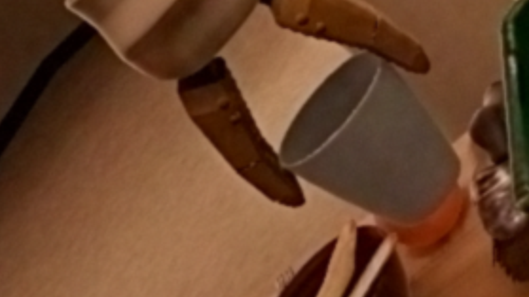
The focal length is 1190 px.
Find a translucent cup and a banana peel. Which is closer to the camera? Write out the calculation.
Translucent cup: pixel (385, 129), depth ≈ 62.1 cm
Banana peel: pixel (342, 275), depth ≈ 89.2 cm
Compare the depths: 62.1 < 89.2
Closer to the camera: translucent cup
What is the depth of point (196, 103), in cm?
60.7
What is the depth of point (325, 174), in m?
0.627
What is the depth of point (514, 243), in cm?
80.0
